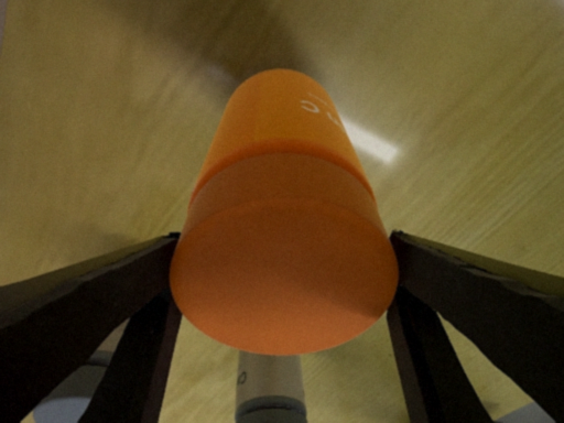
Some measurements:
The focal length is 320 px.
Say the depth of the point at column 177, row 223. Use a full sentence. -> The point at column 177, row 223 lies at roughly 217 millimeters from the camera.
What depth would a depth sensor at the camera report for the orange bottle lid at pixel column 273, row 272? Use a full sentence. -> The camera sees the orange bottle lid at pixel column 273, row 272 at a depth of 66 millimeters.
What depth does the camera see the point at column 90, row 24 at? Use a full sentence. -> The point at column 90, row 24 has a depth from the camera of 149 millimeters.
Need the farther of the point at column 326, row 123 and the point at column 256, row 58 from the camera. Use a full sentence. -> Between the point at column 326, row 123 and the point at column 256, row 58, the object deeper in the scene is the point at column 256, row 58.
Okay, the point at column 557, row 212 versus the point at column 43, row 97: which one's closer to the camera? Use a full sentence. -> Between the point at column 557, row 212 and the point at column 43, row 97, the lens is nearest to the point at column 43, row 97.
i need the depth for the point at column 96, row 364
Use a full sentence. -> Relative to the camera, the point at column 96, row 364 sits at a depth of 169 millimeters.
